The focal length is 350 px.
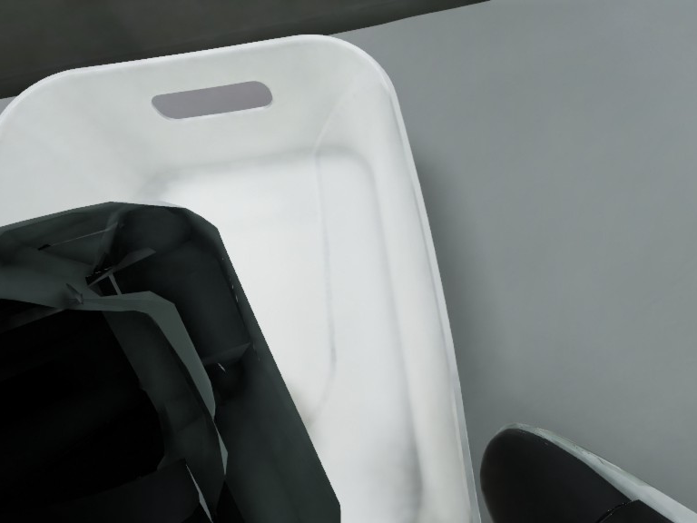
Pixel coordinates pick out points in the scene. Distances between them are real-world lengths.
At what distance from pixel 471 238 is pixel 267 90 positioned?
20.4 centimetres

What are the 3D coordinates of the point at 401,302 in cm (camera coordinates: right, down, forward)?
(3.2, 2.4, 20.2)

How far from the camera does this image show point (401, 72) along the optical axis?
0.28 metres

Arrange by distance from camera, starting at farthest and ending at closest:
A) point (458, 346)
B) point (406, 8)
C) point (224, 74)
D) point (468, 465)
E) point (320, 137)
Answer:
1. point (406, 8)
2. point (320, 137)
3. point (458, 346)
4. point (224, 74)
5. point (468, 465)

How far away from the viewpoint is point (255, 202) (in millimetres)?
262

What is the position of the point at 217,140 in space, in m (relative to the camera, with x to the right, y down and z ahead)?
(-0.088, -0.083, 0.244)

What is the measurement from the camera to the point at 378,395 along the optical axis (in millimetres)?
216

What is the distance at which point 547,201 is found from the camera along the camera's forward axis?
0.780 feet

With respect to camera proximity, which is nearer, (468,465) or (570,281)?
(468,465)

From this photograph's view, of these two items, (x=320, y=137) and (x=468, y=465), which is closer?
(x=468, y=465)

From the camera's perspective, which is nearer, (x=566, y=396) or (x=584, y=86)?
(x=566, y=396)

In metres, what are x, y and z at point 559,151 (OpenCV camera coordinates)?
(0.157, -0.082, 0.247)

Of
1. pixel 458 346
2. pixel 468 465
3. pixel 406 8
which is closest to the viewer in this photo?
pixel 468 465

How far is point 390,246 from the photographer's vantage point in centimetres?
21.6

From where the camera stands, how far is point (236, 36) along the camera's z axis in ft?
1.64

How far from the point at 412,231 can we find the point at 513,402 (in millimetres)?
131

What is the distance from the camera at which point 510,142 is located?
25.3cm

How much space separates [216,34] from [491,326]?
0.53 metres

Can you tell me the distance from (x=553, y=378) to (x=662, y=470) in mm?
75

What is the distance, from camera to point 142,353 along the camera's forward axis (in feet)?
0.06

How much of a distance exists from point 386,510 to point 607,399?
0.15 m

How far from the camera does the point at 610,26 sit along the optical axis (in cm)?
27.0

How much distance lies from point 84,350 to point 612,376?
0.26m
